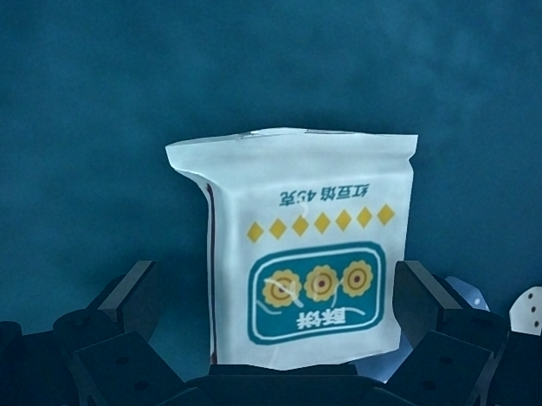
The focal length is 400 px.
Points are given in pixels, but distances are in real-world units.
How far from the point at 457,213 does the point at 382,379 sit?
8.6cm

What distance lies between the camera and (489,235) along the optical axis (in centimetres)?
20.0

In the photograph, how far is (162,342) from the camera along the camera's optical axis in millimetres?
162

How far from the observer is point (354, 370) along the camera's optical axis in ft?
0.272

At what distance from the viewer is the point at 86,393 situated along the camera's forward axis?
0.251 ft

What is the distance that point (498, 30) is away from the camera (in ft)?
0.571

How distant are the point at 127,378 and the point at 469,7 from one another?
18.6 centimetres

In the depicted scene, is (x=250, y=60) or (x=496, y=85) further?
(x=496, y=85)

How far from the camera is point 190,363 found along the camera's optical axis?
168 mm

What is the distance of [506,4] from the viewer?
0.565 feet

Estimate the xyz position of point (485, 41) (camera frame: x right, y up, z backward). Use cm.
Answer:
(9.4, 7.1, -17.4)

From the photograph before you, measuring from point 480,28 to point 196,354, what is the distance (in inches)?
7.32

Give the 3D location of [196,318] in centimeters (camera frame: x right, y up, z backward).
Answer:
(-3.1, -4.8, -16.4)

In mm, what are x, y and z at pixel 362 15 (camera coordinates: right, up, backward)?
(36, 73, -155)

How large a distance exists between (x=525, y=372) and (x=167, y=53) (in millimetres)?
140

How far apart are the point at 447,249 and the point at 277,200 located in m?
0.108

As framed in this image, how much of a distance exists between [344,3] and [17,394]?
160 millimetres

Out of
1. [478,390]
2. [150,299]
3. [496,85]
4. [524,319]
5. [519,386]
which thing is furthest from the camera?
[524,319]

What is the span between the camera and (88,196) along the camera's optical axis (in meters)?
0.141

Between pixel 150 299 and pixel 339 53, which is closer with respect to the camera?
pixel 150 299

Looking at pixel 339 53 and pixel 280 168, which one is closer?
pixel 280 168

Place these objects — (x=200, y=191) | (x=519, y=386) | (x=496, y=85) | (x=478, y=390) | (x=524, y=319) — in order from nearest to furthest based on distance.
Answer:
(x=478, y=390) → (x=519, y=386) → (x=200, y=191) → (x=496, y=85) → (x=524, y=319)

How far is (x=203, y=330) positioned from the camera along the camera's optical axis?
0.166 meters
